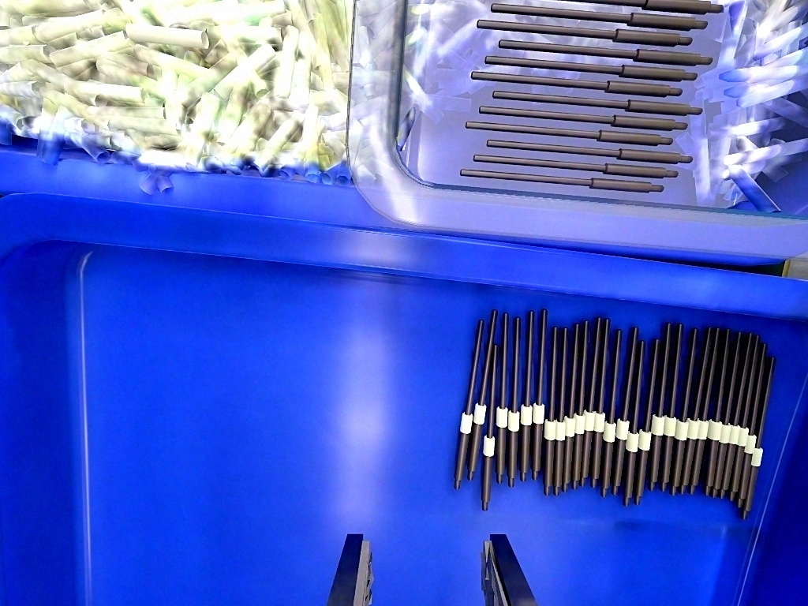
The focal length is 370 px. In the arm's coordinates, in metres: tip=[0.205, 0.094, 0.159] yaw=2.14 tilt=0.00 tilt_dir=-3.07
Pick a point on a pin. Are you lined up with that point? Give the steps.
Pin: pixel (587, 428)
Where the gripper would land: (415, 418)
Error right in the picture ~ 0.085 m
Error up in the picture ~ -0.002 m
Picture right, in the arm's axes = (cos(yaw), sin(yaw)) = (cos(2.14), sin(2.14)) = (-0.539, 0.842)
Picture up, in the arm's axes = (-sin(yaw), cos(yaw)) = (-0.842, -0.539)
Move = error right * picture right + error up * picture up = 0.085 * (-0.539, 0.842) + (-0.002) * (-0.842, -0.539) = (-0.044, 0.073) m
New position = tip + move = (0.205, 0.094) + (-0.044, 0.073) = (0.161, 0.167) m
Distance to move = sqrt((-0.044)**2 + 0.073**2) = 0.085 m
Lined up (within 0.02 m)? 0.085 >= 0.02, so no
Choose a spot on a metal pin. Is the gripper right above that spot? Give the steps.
Metal pin: pixel (636, 169)
Where the gripper would land: (415, 418)
Error right in the picture ~ 0.094 m
Error up in the picture ~ 0.120 m
Picture right, in the arm's axes = (cos(yaw), sin(yaw)) = (cos(2.14), sin(2.14)) = (-0.539, 0.842)
Picture up, in the arm's axes = (-sin(yaw), cos(yaw)) = (-0.842, -0.539)
Move = error right * picture right + error up * picture up = 0.094 * (-0.539, 0.842) + 0.120 * (-0.842, -0.539) = (-0.152, 0.014) m
New position = tip + move = (0.205, 0.094) + (-0.152, 0.014) = (0.053, 0.108) m
Distance to move = sqrt((-0.152)**2 + 0.014**2) = 0.153 m
Lined up (within 0.02 m)? 0.153 >= 0.02, so no
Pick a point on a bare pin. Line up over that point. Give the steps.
Bare pin: pixel (645, 17)
Where the gripper would land: (415, 418)
Error right in the picture ~ 0.092 m
Error up in the picture ~ 0.180 m
Picture right, in the arm's axes = (cos(yaw), sin(yaw)) = (cos(2.14), sin(2.14)) = (-0.539, 0.842)
Picture up, in the arm's axes = (-sin(yaw), cos(yaw)) = (-0.842, -0.539)
Move = error right * picture right + error up * picture up = 0.092 * (-0.539, 0.842) + 0.180 * (-0.842, -0.539) = (-0.201, -0.020) m
New position = tip + move = (0.205, 0.094) + (-0.201, -0.020) = (0.004, 0.074) m
Distance to move = sqrt((-0.201)**2 + (-0.020)**2) = 0.202 m
Lined up to begin with (within 0.02 m)? 0.202 >= 0.02, so no
